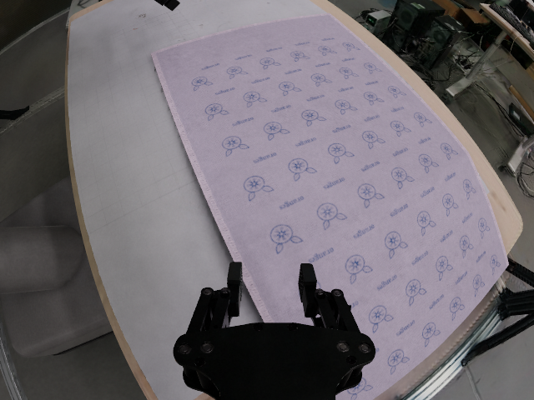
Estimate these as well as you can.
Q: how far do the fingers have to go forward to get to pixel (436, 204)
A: 4.5 inches.
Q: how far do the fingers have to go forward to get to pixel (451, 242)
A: 3.5 inches.
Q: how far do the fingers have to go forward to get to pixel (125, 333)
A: 0.5 inches.
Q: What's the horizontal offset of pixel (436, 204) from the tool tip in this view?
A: 8.0 inches right.
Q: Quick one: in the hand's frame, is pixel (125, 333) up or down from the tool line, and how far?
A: 3.8 inches down.
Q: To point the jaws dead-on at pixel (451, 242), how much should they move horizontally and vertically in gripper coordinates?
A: 8.8 inches right / 1.7 inches down.
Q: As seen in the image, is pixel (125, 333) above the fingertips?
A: No.
